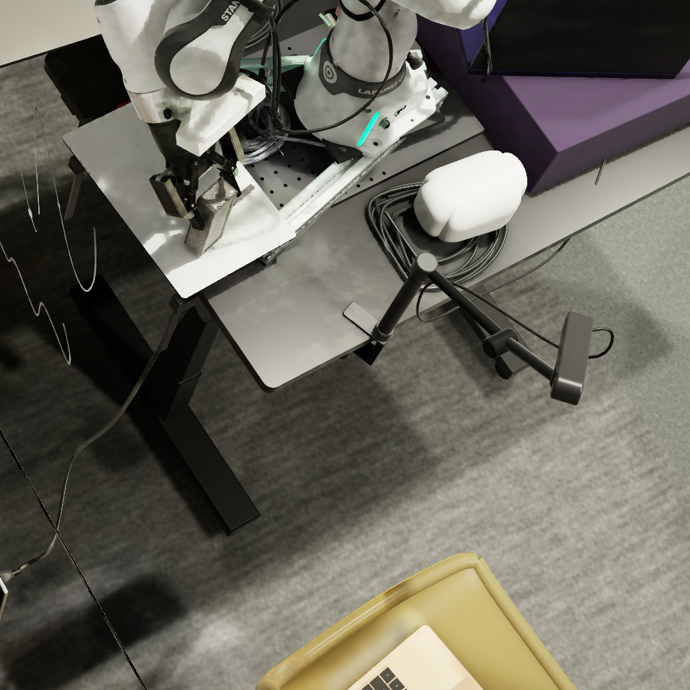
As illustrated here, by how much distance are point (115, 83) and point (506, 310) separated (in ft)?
4.393

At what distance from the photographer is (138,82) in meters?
1.990

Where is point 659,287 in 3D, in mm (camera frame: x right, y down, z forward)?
(712, -130, 3629)

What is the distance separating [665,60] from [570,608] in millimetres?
1196

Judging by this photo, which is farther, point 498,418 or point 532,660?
point 498,418

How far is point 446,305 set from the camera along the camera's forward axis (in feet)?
11.299

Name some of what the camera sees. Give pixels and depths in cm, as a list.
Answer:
- black cable coil (410, 184): 242.5 cm
- grey cable coil (267, 121): 239.3 cm
- white case (484, 204): 234.2 cm

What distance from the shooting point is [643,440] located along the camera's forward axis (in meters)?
3.421

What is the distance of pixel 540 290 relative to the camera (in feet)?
11.588

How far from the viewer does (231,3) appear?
183.5 centimetres

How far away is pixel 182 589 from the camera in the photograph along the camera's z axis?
2978 millimetres

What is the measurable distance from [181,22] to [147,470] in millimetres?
1353

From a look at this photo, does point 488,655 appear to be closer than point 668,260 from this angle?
Yes

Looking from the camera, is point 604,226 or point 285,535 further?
point 604,226

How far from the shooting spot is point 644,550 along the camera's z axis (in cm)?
329.3

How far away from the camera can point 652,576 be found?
326.9cm

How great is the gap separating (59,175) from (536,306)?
1061mm

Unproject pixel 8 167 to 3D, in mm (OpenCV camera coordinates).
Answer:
(-693, -365, 3303)
